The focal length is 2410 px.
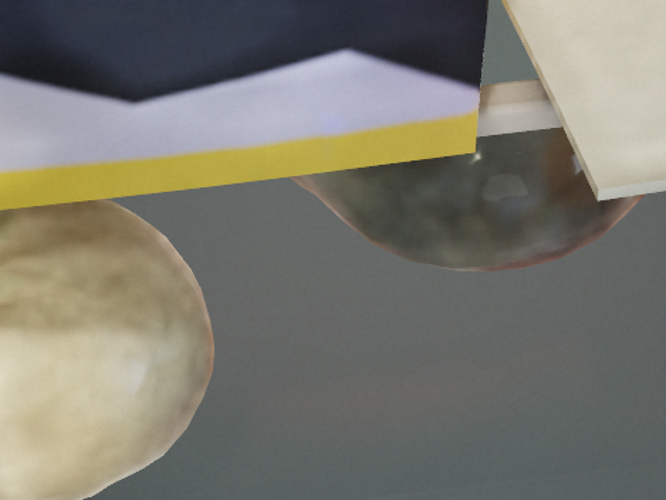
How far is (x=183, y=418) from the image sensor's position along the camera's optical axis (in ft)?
1.761

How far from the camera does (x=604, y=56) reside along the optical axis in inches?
15.78

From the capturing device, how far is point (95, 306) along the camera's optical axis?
1.692 ft

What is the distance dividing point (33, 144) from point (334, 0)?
0.055 metres

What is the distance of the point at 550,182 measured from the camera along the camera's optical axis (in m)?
0.539

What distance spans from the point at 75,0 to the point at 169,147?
0.125 feet

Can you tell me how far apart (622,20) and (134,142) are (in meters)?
0.086

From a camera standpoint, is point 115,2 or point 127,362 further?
point 127,362

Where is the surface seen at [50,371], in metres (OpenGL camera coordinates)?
(-0.059, -0.025, -0.506)

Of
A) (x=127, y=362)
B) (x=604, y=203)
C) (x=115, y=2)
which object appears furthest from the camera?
(x=604, y=203)

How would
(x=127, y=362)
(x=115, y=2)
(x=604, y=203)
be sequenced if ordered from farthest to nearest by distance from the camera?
(x=604, y=203), (x=127, y=362), (x=115, y=2)

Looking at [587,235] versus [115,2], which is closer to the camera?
[115,2]

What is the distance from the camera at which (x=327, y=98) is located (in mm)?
386

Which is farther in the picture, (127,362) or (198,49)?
(127,362)

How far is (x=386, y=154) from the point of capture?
0.400 m

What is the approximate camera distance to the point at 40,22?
363mm

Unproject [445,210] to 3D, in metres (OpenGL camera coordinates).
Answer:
(0.025, 0.009, -0.539)

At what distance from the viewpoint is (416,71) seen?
1.261 feet

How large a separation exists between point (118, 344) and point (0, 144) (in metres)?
0.135

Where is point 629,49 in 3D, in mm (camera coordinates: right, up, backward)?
(50, 34, -401)

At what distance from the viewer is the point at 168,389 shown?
0.523m

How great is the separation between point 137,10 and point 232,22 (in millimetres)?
15
